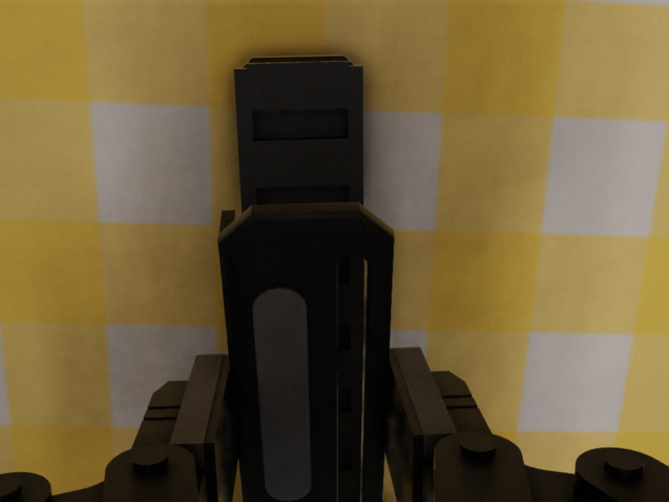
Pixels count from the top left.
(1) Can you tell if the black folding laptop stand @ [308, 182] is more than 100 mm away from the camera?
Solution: Yes
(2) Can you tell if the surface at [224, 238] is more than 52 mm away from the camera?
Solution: Yes
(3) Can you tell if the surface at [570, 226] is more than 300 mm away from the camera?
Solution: No
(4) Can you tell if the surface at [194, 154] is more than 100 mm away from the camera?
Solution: Yes
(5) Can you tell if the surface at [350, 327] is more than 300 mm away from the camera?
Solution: No
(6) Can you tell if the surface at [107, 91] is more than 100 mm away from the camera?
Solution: Yes
